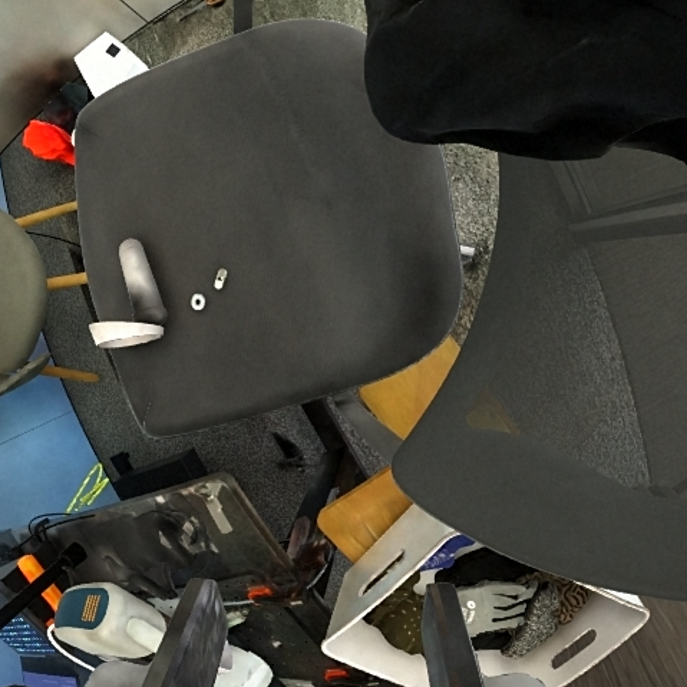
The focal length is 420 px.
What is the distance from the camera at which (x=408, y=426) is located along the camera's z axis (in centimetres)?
123.3

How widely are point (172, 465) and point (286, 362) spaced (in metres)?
0.959

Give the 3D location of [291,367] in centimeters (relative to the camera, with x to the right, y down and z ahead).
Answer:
(-5.8, 2.8, 46.7)

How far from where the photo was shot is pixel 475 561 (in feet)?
1.779

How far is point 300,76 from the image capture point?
0.416 meters

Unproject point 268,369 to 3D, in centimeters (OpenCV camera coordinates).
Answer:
(-8.5, 3.0, 47.2)

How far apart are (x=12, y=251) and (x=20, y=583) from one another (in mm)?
781

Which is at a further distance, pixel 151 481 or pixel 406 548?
pixel 151 481

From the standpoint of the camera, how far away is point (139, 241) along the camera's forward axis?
490mm

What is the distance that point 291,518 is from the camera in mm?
1380

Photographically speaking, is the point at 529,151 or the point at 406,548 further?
the point at 406,548

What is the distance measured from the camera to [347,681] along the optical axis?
0.541 metres

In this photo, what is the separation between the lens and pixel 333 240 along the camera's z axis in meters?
0.448

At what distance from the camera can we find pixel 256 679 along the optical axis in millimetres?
516

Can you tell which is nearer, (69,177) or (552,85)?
(552,85)

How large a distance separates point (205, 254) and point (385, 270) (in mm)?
213

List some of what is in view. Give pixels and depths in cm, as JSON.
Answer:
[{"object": "white plastic storage bin", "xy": [380, 661], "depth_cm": 48.5}, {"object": "grey speckled cloth", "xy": [541, 616], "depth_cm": 50.2}, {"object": "grey glove", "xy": [501, 614], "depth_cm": 52.1}]

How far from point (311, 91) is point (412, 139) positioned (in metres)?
0.368
